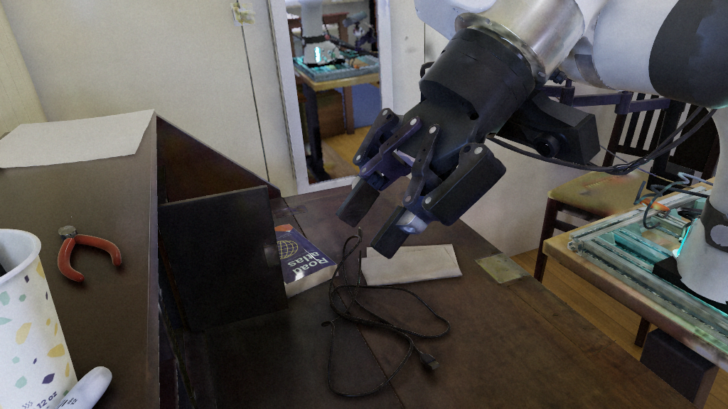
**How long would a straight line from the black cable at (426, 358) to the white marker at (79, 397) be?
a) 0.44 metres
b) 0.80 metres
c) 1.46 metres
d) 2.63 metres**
a

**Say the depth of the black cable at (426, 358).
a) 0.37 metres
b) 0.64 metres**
b

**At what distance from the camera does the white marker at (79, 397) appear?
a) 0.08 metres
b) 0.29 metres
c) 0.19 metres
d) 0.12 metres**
b

